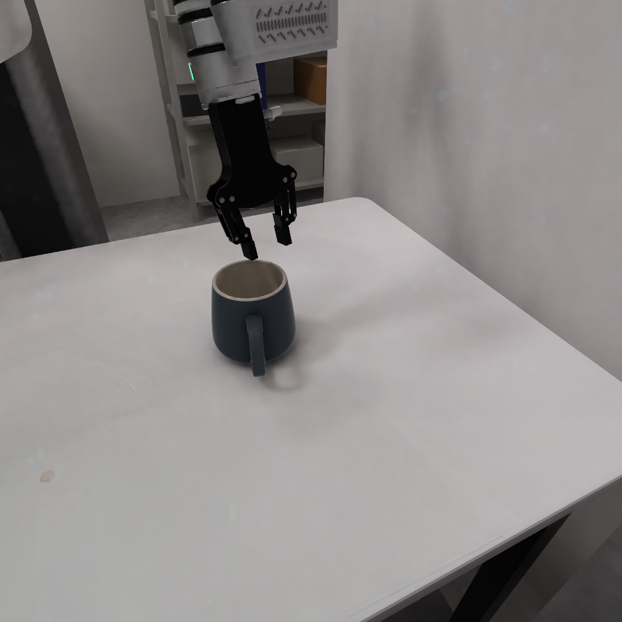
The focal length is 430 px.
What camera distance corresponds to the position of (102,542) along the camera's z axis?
1.031ft

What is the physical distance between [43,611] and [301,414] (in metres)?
0.231

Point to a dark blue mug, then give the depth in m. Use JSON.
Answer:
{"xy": [256, 293], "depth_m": 0.501}

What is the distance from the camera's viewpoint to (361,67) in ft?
2.398

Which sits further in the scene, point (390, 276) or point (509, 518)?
point (390, 276)

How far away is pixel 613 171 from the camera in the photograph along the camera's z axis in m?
0.403

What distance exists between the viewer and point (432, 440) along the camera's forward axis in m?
0.386

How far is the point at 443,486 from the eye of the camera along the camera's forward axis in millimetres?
351

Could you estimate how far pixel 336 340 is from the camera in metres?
0.491

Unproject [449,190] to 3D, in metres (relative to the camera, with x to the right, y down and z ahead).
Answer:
(0.197, -0.171, 0.609)

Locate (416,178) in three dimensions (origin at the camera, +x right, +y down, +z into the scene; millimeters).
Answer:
(165, -208, 671)

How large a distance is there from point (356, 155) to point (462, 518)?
0.669m

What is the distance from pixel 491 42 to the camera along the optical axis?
0.487m

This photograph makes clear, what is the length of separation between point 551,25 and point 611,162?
5.92 inches

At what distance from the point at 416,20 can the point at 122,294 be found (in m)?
0.543

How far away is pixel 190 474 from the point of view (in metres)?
0.358

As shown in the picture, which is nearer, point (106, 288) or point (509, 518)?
point (509, 518)

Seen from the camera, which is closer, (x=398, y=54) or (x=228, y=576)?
(x=228, y=576)
